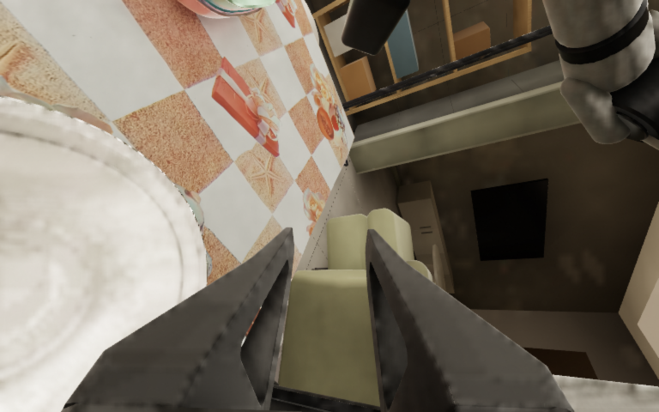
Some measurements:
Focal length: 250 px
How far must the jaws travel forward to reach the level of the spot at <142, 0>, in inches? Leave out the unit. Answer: 5.6
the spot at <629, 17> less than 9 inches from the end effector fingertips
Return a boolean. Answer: false
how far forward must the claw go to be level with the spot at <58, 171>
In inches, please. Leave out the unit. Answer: 0.4
